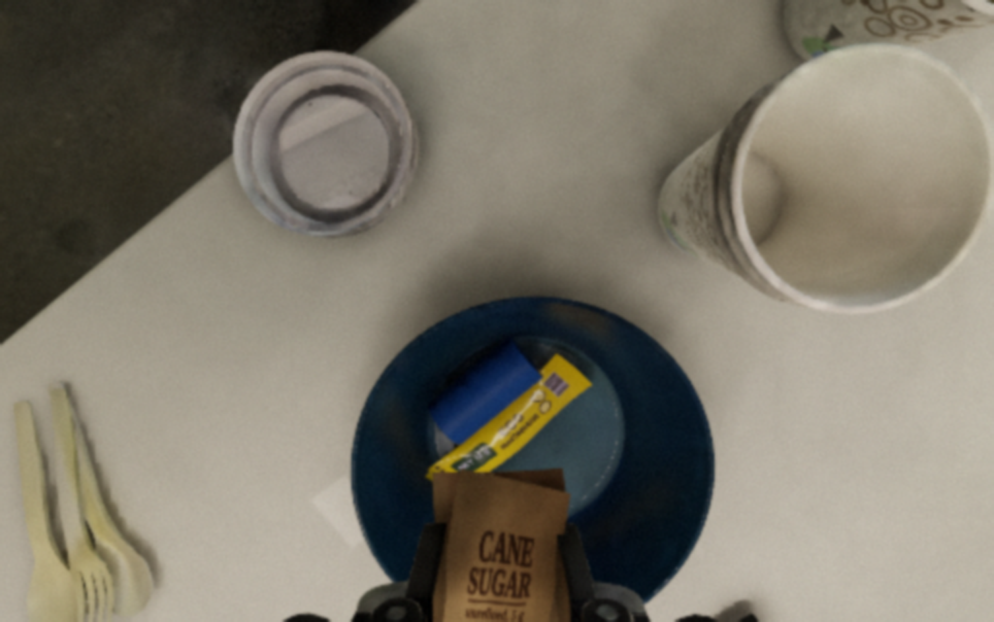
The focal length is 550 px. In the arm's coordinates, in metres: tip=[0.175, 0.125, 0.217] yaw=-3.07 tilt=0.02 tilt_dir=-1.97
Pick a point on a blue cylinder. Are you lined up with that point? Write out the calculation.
Blue cylinder: at (496, 391)
Where the gripper would land: (496, 414)
Error right in the picture ≈ 0.000 m
Error up in the picture ≈ 0.015 m
Picture right, in the arm's axes = (cos(yaw), sin(yaw)) = (cos(-3.07), sin(-3.07)) = (-0.997, -0.072)
Picture up, in the arm's axes = (-sin(yaw), cos(yaw)) = (0.072, -0.997)
Move = error right × picture right + error up × picture up = 0.000 × (-0.997, -0.072) + 0.015 × (0.072, -0.997) = (0.001, -0.015) m
Target = tip + move = (0.175, 0.125) + (0.001, -0.015) = (0.176, 0.110) m
Distance to move = √(0.001² + (-0.015)²) = 0.015 m
Lined up (within 0.02 m)? 0.015 < 0.02, so yes
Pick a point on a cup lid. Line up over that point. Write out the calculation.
Cup lid: at (298, 168)
Where the gripper would land: (496, 414)
Error right in the picture ≈ -0.105 m
Error up in the picture ≈ 0.134 m
Picture right, in the arm's axes = (cos(yaw), sin(yaw)) = (cos(-3.07), sin(-3.07)) = (-0.997, -0.072)
Picture up, in the arm's axes = (-sin(yaw), cos(yaw)) = (0.072, -0.997)
Move = error right × picture right + error up × picture up = -0.105 × (-0.997, -0.072) + 0.134 × (0.072, -0.997) = (0.114, -0.126) m
Target = tip + move = (0.175, 0.125) + (0.114, -0.126) = (0.289, -0.001) m
Distance to move = √(0.114² + (-0.126)²) = 0.170 m
Already lined up (within 0.02 m)? 0.170 ≥ 0.02, so no
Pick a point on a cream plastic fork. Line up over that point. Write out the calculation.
Cream plastic fork: at (70, 521)
Where the gripper would land: (496, 414)
Error right in the picture ≈ -0.246 m
Error up in the picture ≈ -0.066 m
Picture right, in the arm's axes = (cos(yaw), sin(yaw)) = (cos(-3.07), sin(-3.07)) = (-0.997, -0.072)
Picture up, in the arm's axes = (-sin(yaw), cos(yaw)) = (0.072, -0.997)
Move = error right × picture right + error up × picture up = -0.246 × (-0.997, -0.072) + (-0.066) × (0.072, -0.997) = (0.241, 0.084) m
Target = tip + move = (0.175, 0.125) + (0.241, 0.084) = (0.416, 0.209) m
Distance to move = √(0.241² + 0.084²) = 0.255 m
Already lined up (within 0.02 m)? 0.255 ≥ 0.02, so no
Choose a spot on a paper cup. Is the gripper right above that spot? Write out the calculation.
Paper cup: at (847, 193)
Where the gripper would land: (496, 414)
Error right in the picture ≈ 0.158 m
Error up in the picture ≈ 0.116 m
Picture right, in the arm's axes = (cos(yaw), sin(yaw)) = (cos(-3.07), sin(-3.07)) = (-0.997, -0.072)
Picture up, in the arm's axes = (-sin(yaw), cos(yaw)) = (0.072, -0.997)
Move = error right × picture right + error up × picture up = 0.158 × (-0.997, -0.072) + 0.116 × (0.072, -0.997) = (-0.149, -0.127) m
Target = tip + move = (0.175, 0.125) + (-0.149, -0.127) = (0.026, -0.002) m
Distance to move = √((-0.149)² + (-0.127)²) = 0.196 m
Lined up (within 0.02 m)? 0.196 ≥ 0.02, so no
